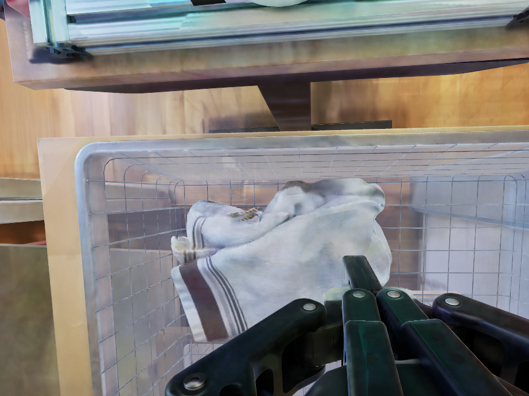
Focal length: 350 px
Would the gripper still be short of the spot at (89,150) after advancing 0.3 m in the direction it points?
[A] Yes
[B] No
[B] No
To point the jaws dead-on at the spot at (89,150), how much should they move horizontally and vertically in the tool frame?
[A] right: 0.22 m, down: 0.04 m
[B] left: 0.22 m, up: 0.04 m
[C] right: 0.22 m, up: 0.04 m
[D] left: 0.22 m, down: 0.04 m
[B] left: 0.22 m, up: 0.04 m
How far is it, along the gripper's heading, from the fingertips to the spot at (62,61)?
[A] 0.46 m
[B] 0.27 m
[B] 0.27 m
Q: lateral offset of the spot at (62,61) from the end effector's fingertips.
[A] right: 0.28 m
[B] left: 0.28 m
[B] left: 0.28 m
